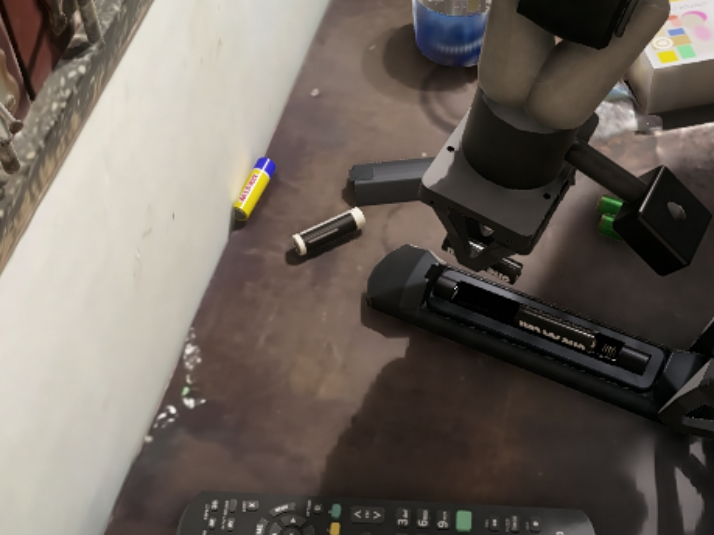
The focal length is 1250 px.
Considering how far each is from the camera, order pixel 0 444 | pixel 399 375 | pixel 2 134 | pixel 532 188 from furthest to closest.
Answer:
pixel 399 375, pixel 532 188, pixel 0 444, pixel 2 134

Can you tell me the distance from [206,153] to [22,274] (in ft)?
0.763

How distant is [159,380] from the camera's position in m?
0.748

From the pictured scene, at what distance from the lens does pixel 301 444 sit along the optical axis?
28.86 inches

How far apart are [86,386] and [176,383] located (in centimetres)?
12.9

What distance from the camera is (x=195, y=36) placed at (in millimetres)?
706

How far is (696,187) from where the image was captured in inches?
33.30

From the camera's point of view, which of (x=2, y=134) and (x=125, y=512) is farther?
(x=125, y=512)

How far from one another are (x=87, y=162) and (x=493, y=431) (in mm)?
291

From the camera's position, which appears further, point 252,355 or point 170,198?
point 252,355

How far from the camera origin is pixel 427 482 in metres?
0.714

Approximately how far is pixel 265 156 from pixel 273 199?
4.2cm

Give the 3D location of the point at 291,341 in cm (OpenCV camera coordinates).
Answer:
(-4.1, 4.6, 78.0)

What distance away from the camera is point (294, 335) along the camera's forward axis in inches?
30.81

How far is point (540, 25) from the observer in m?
0.611

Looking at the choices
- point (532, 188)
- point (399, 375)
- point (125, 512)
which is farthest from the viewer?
point (399, 375)

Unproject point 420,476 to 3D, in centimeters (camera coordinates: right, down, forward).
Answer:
(3.7, 12.0, 71.6)

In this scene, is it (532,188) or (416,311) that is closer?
(532,188)

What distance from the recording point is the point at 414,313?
30.46 inches

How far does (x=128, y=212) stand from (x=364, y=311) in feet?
0.640

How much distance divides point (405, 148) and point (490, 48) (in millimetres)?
263

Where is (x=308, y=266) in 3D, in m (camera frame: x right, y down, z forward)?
(-0.032, 0.000, 0.817)

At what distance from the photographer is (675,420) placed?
27.97 inches
